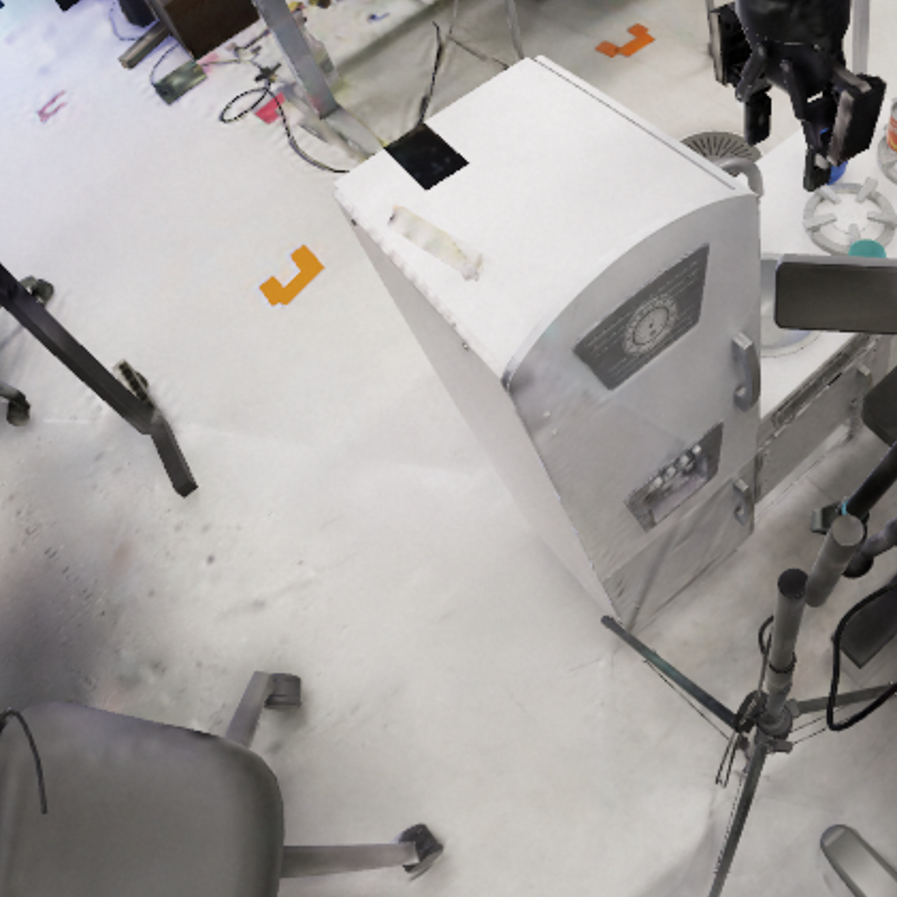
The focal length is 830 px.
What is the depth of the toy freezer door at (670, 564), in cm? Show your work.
Actual size ≈ 24.5 cm
Edges: (614, 611), (754, 496)
Apparent size = √((754 - 614)² + (611 - 496)²) = 181 px
Distance from the camera = focal length · actual size / apparent size = 830 · 24.5 / 181 = 112.3 cm
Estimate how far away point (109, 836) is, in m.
0.768
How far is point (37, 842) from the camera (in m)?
0.768
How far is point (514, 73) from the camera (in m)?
0.808
